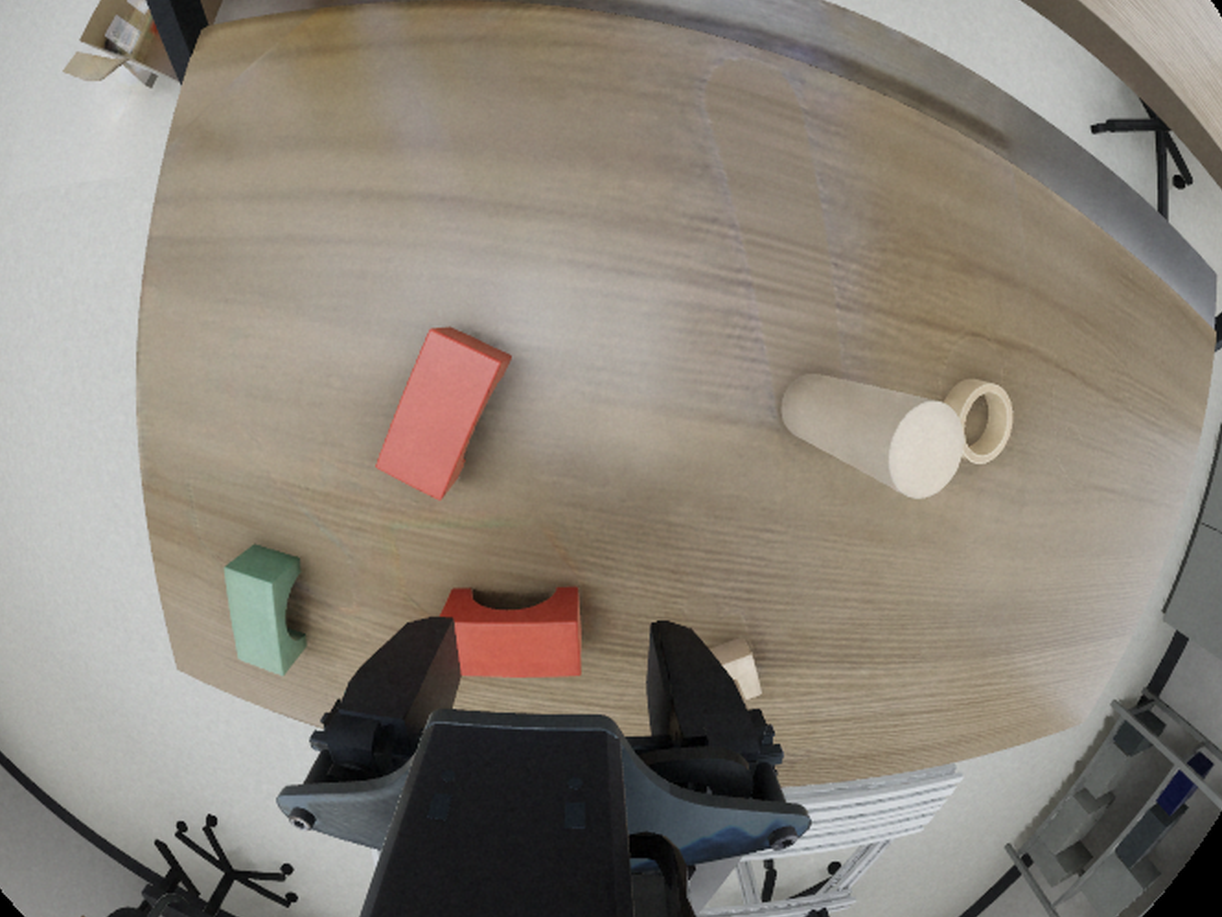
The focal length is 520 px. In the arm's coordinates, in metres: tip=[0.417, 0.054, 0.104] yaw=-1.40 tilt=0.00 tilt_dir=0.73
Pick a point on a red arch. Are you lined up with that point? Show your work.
Red arch: pixel (532, 639)
Spot straight below the gripper: (563, 523)
Gap right in the image ≈ -0.012 m
Gap up in the image ≈ -0.043 m
Image right, in the arm's axes = (cos(yaw), sin(yaw)) = (cos(-1.40), sin(-1.40)) = (0.170, -0.985)
Image up, in the arm's axes = (-sin(yaw), cos(yaw)) = (0.985, 0.170)
Move = gap right × image right + gap up × image up = -0.012 × (0.170, -0.985) + (-0.043) × (0.985, 0.170) = (-0.044, 0.005) m
Goal = tip + move = (0.417, 0.054) + (-0.044, 0.005) = (0.373, 0.059) m
Distance to move = √((-0.044)² + 0.005²) = 0.044 m
Lined up (within 0.02 m)? 0.044 ≥ 0.02, so no
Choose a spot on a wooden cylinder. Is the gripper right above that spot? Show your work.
Wooden cylinder: pixel (911, 450)
Spot straight below the gripper: (563, 523)
Gap right in the image ≈ 0.104 m
Gap up in the image ≈ 0.056 m
Image right, in the arm's axes = (cos(yaw), sin(yaw)) = (cos(-1.40), sin(-1.40)) = (0.170, -0.985)
Image up, in the arm's axes = (-sin(yaw), cos(yaw)) = (0.985, 0.170)
Move = gap right × image right + gap up × image up = 0.104 × (0.170, -0.985) + 0.056 × (0.985, 0.170) = (0.073, -0.093) m
Goal = tip + move = (0.417, 0.054) + (0.073, -0.093) = (0.490, -0.039) m
Distance to move = √(0.073² + (-0.093)²) = 0.118 m
Lined up (within 0.02 m)? 0.118 ≥ 0.02, so no
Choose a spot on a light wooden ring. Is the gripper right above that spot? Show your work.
Light wooden ring: pixel (970, 387)
Spot straight below the gripper: (563, 523)
Gap right in the image ≈ 0.198 m
Gap up in the image ≈ 0.065 m
Image right, in the arm's axes = (cos(yaw), sin(yaw)) = (cos(-1.40), sin(-1.40)) = (0.170, -0.985)
Image up, in the arm's axes = (-sin(yaw), cos(yaw)) = (0.985, 0.170)
Move = gap right × image right + gap up × image up = 0.198 × (0.170, -0.985) + 0.065 × (0.985, 0.170) = (0.098, -0.184) m
Goal = tip + move = (0.417, 0.054) + (0.098, -0.184) = (0.515, -0.130) m
Distance to move = √(0.098² + (-0.184)²) = 0.208 m
Lined up (within 0.02 m)? 0.208 ≥ 0.02, so no
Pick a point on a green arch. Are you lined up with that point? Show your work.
Green arch: pixel (256, 628)
Spot straight below the gripper: (563, 523)
Gap right in the image ≈ -0.155 m
Gap up in the image ≈ -0.055 m
Image right, in the arm's axes = (cos(yaw), sin(yaw)) = (cos(-1.40), sin(-1.40)) = (0.170, -0.985)
Image up, in the arm's axes = (-sin(yaw), cos(yaw)) = (0.985, 0.170)
Move = gap right × image right + gap up × image up = -0.155 × (0.170, -0.985) + (-0.055) × (0.985, 0.170) = (-0.081, 0.143) m
Goal = tip + move = (0.417, 0.054) + (-0.081, 0.143) = (0.336, 0.197) m
Distance to move = √((-0.081)² + 0.143²) = 0.164 m
Lined up (within 0.02 m)? 0.164 ≥ 0.02, so no
